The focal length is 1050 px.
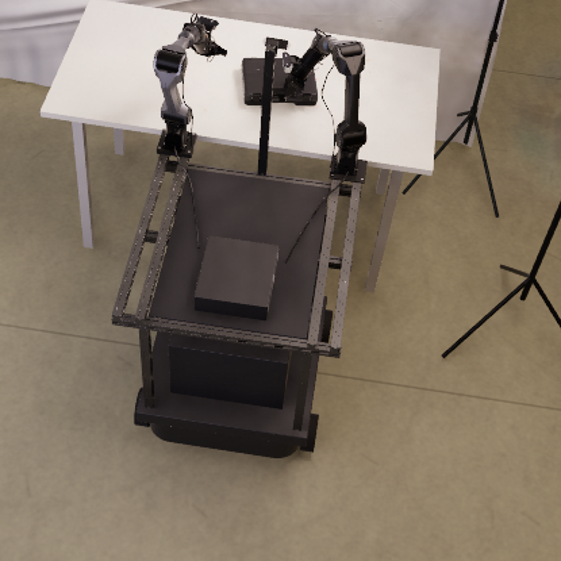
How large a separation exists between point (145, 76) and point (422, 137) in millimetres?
1048

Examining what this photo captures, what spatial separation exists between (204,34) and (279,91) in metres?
0.426

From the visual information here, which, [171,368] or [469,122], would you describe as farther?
[469,122]

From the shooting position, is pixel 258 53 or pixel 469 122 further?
pixel 469 122

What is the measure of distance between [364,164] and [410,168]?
0.551 feet

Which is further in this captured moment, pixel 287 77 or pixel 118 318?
pixel 287 77

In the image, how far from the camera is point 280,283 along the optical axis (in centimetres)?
338.6

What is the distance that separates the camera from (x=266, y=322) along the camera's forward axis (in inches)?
129.13

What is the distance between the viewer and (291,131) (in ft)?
12.516

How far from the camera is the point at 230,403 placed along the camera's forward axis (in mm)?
3653

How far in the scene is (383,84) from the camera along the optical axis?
4.026 metres

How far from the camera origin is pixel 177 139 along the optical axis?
3.630m

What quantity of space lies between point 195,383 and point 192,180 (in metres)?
0.702

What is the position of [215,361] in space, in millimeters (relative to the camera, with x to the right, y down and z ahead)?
(-215, 269, 3484)

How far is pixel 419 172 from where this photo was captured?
3.759 meters

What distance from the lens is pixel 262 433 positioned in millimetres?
3594

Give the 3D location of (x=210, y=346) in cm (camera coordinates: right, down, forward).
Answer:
(-23.2, 21.8, 345.9)

